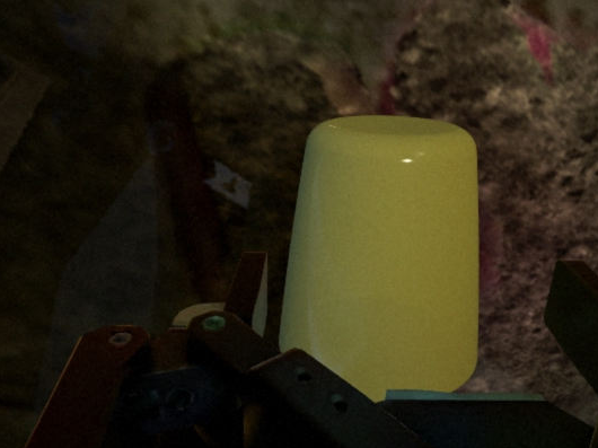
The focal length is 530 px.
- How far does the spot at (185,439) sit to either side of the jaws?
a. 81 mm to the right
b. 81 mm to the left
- b
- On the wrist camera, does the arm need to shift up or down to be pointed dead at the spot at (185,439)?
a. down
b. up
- a
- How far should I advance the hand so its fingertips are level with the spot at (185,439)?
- 16 mm
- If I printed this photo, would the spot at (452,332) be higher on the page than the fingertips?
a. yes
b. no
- b
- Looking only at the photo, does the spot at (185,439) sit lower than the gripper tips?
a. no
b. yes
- b
